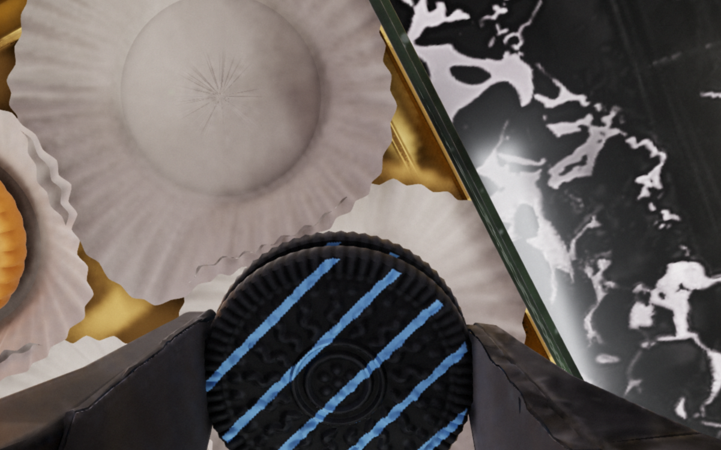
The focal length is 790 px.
Query: Camera distance of the spot at (654, 110)?
Result: 208 millimetres.
Query: How far from the camera would you say the spot at (220, 290) is?
Result: 198 millimetres.
Query: What distance is the spot at (395, 98) from the camera at?
Result: 205 millimetres.
Query: Which has the larger depth value, the spot at (397, 310) or the spot at (415, 203)?
Result: The spot at (415, 203).
Query: How far into the scene is the spot at (416, 291), counting from the camera?
Result: 127 millimetres.
Query: depth from camera for the spot at (314, 372)
Result: 132 millimetres.
